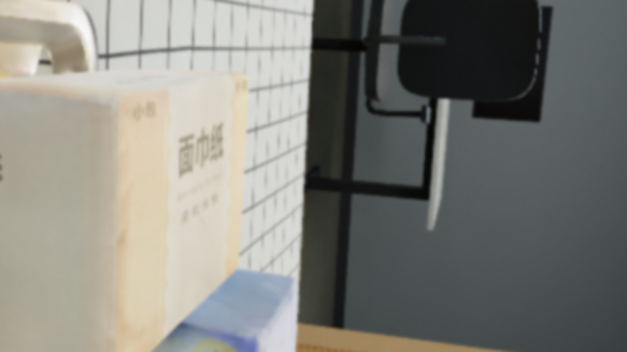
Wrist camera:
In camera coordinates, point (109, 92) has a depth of 24 cm.
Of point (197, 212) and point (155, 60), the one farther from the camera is point (155, 60).
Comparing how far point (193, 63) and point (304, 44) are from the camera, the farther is point (304, 44).
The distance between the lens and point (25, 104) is 24 cm.
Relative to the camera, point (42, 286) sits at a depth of 25 cm.
